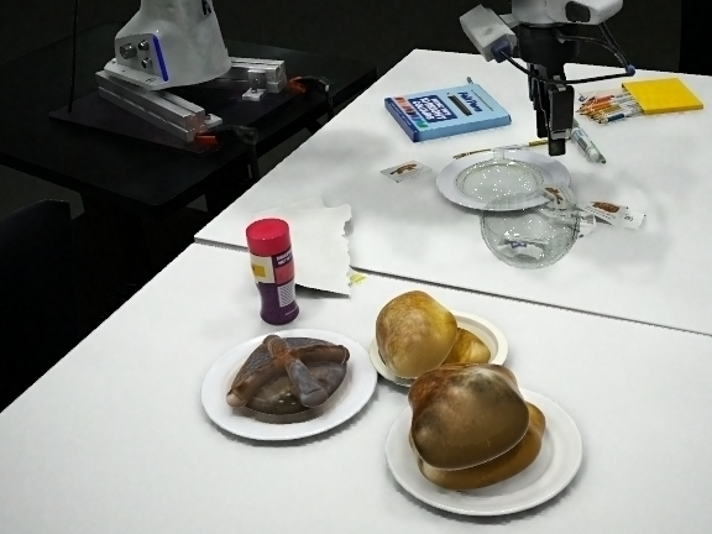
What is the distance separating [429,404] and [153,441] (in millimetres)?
305

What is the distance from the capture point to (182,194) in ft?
4.995

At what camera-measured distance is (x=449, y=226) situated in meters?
1.378

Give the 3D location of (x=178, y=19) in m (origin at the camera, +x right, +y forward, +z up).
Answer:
(-0.283, 1.641, 0.395)

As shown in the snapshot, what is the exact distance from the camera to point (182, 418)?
1.081 metres

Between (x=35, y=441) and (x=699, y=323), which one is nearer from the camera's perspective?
(x=35, y=441)

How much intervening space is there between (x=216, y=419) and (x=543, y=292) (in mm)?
423

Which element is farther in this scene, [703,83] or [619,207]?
[703,83]

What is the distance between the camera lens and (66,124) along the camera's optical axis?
1.759m

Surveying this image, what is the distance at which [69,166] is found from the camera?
5.331ft

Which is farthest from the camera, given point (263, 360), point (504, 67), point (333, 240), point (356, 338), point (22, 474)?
point (504, 67)

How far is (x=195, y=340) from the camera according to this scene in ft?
3.940

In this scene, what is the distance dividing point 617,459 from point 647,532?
9.4 centimetres

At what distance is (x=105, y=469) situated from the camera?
3.358ft

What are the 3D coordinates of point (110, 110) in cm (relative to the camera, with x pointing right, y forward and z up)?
(-42.2, 177.5, 26.9)

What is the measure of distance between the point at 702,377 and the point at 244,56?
3.977ft

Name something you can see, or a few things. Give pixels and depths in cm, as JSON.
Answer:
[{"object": "brown bread roll", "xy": [461, 418], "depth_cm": 91.5}, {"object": "dark brown bread", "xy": [296, 362], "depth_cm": 106.2}, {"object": "golden bread roll", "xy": [422, 333], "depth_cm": 105.3}, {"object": "white plate", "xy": [539, 488], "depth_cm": 93.3}, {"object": "glass bowl", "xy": [506, 211], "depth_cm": 132.6}]

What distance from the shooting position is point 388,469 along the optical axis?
987 mm
